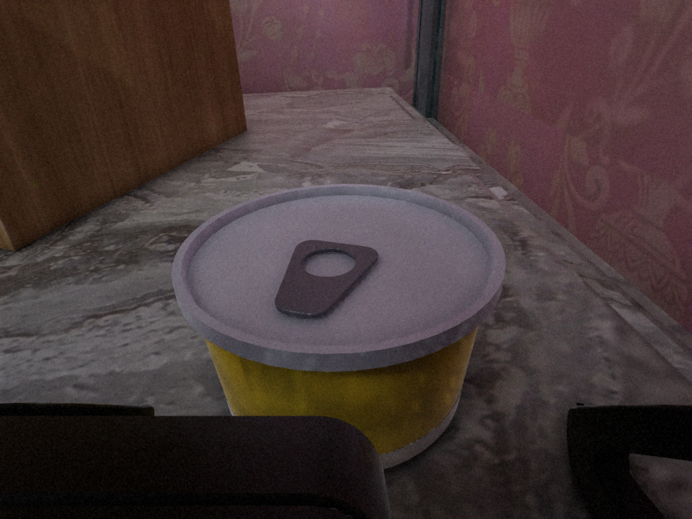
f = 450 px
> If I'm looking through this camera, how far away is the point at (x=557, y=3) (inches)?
11.3 in
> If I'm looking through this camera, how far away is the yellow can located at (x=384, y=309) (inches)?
3.4 in
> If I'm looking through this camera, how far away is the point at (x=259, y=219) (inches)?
4.8 in
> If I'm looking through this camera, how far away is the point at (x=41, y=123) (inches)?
7.8 in
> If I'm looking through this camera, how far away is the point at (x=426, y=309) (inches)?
3.4 in
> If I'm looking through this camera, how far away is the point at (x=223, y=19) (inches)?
12.1 in
